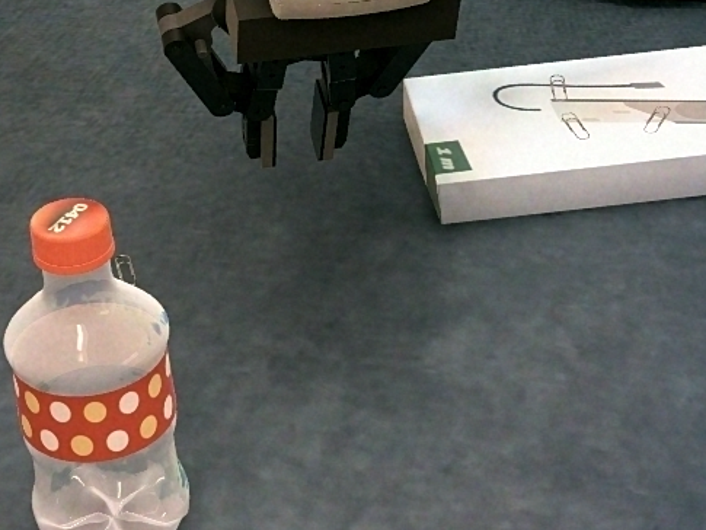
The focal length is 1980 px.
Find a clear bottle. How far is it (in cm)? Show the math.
Pixel: (63, 380)
Edges: (17, 409), (174, 390)
Span in the image = sqrt((174 - 17)^2 + (409 - 390)^2) = 158 px
Physical span ≈ 6.0 cm
Depth = focal length * physical span / span in the image = 1980 * 6.0 / 158 = 75.2 cm
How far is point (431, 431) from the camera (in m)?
0.845
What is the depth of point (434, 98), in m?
1.038
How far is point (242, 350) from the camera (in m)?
0.908
